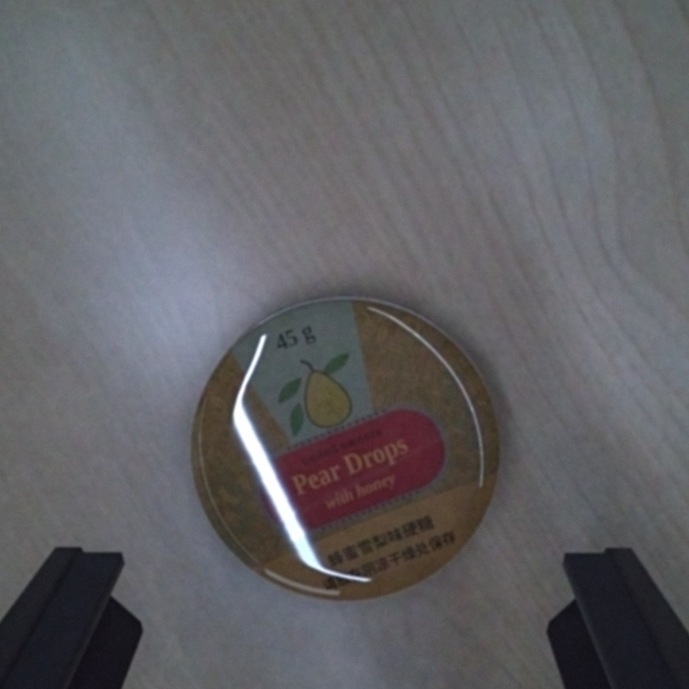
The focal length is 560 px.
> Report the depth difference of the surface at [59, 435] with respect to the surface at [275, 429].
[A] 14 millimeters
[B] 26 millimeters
[B]
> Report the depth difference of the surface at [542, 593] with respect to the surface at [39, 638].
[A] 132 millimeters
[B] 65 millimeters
[B]
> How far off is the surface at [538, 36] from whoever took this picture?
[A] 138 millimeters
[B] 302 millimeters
[A]
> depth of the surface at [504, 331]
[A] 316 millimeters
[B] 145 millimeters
[B]
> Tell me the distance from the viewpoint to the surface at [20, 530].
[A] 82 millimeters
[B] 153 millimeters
[B]
